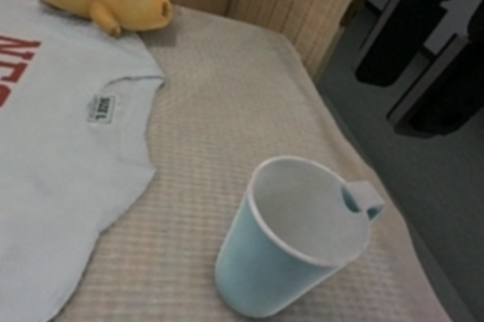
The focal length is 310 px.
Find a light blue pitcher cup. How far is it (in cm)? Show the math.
Pixel: (312, 218)
Edge pixels: (267, 316), (328, 169)
Apparent span = √((328 - 267)² + (316 - 169)²) = 159 px
Actual span ≈ 11.4 cm
Distance = focal length · actual span / apparent span = 310 · 11.4 / 159 = 22.2 cm
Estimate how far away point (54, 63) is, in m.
0.383
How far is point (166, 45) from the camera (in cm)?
50.1
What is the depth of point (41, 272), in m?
0.217
